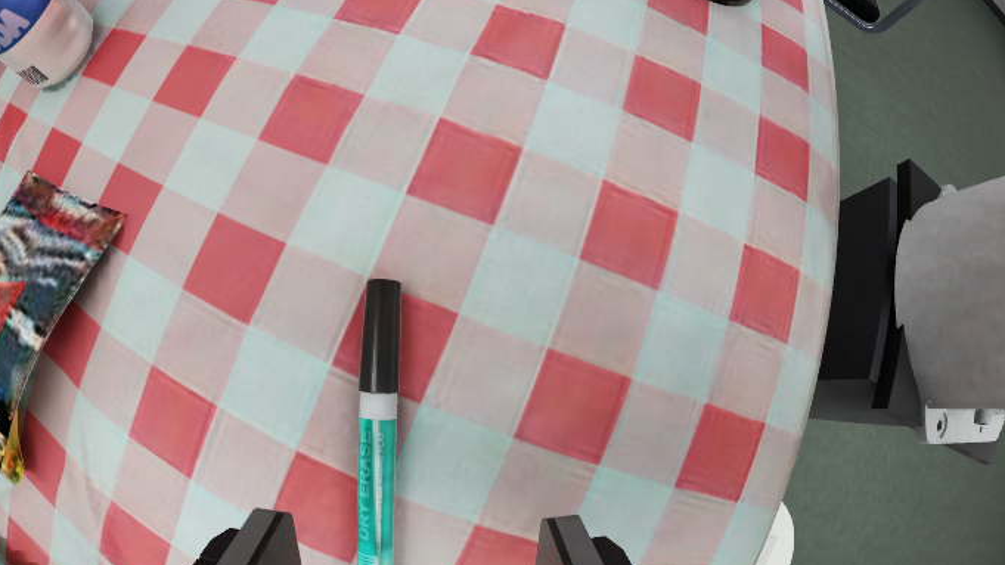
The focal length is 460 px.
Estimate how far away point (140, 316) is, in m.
0.19
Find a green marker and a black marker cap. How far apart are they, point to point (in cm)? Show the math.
Green marker: at (381, 483), depth ≈ 15.9 cm
Black marker cap: at (375, 313), depth ≈ 17.4 cm
Gap in the image plane ≈ 6.5 cm
Depth gap = 17.4 - 15.9 = 1.5 cm
Distance = √(gap in the image plane² + depth gap²) = √(6.5² + 1.5²) = 6.7 cm
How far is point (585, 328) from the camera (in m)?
0.19
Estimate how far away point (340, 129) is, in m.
0.21
